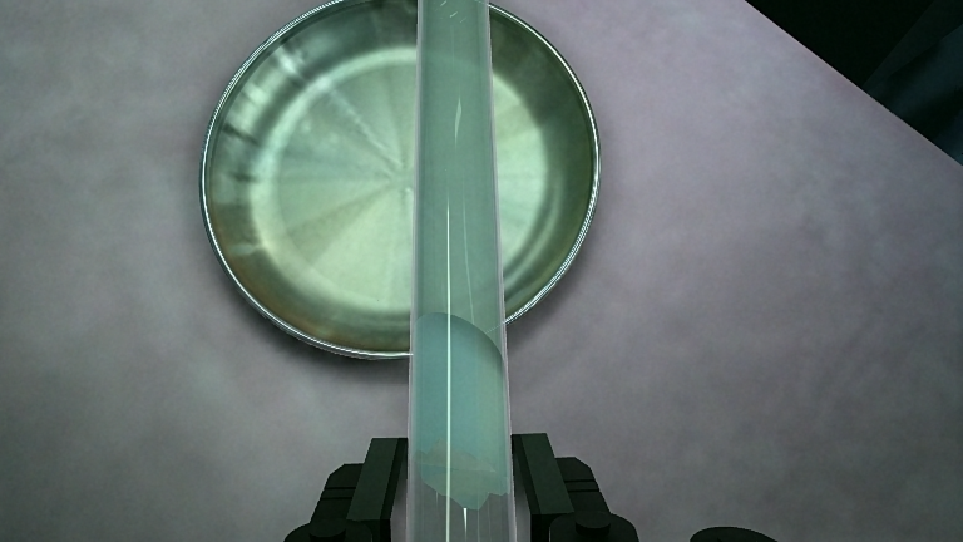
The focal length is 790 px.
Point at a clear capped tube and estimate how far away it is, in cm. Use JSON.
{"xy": [470, 299], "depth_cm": 16.2}
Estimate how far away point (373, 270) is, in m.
0.28
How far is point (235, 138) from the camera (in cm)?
28.7
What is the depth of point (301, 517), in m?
0.26
